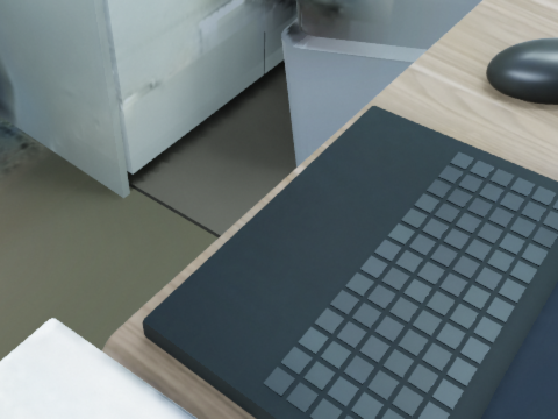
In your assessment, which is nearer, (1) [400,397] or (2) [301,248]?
(1) [400,397]

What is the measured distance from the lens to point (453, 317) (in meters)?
0.582

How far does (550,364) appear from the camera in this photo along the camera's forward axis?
20.13 inches

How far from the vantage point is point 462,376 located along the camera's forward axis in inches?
21.63

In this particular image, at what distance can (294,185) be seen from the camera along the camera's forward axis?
0.668 metres

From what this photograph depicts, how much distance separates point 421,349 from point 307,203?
0.496ft

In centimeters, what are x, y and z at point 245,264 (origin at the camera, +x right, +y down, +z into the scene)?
(-2.4, 4.0, 61.1)

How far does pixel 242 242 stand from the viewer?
2.053ft

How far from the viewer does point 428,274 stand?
23.92 inches

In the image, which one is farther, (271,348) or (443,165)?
(443,165)

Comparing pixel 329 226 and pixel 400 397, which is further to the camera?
pixel 329 226

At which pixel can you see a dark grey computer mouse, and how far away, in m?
[557,76], 0.754 m

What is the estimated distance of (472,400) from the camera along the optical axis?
0.538m

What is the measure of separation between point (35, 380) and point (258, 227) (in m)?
0.223

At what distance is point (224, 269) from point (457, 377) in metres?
0.175

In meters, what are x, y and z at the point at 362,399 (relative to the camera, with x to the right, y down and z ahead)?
(0.052, 0.119, 0.536)

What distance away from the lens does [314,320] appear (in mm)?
579

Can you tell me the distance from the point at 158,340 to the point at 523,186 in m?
0.306
